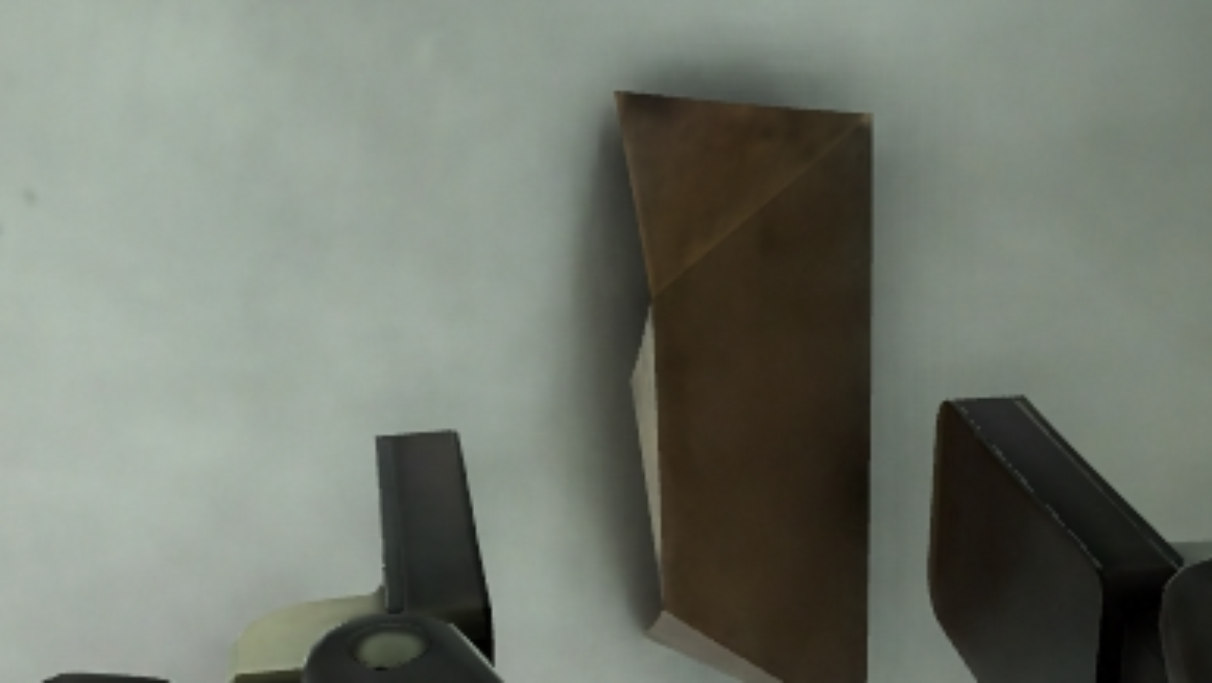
Query: Measure the width of the brown angular block from the image.
Result: 2.4cm
Query: For this image, determine the depth of the brown angular block.
Result: 18.7cm
Query: How long is the brown angular block physically?
Result: 6.0cm
